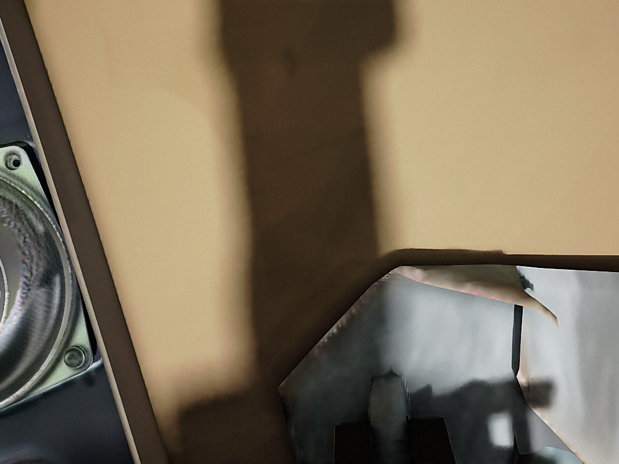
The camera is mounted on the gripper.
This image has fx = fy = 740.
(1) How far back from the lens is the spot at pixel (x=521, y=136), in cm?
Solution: 19.3 cm
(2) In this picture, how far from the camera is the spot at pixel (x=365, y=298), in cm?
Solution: 18.5 cm
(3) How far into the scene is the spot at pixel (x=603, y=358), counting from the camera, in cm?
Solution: 18.1 cm
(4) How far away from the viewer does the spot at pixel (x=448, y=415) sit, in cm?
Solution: 18.2 cm
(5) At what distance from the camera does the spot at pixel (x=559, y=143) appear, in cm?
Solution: 19.2 cm
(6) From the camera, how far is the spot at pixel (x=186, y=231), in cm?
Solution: 19.7 cm
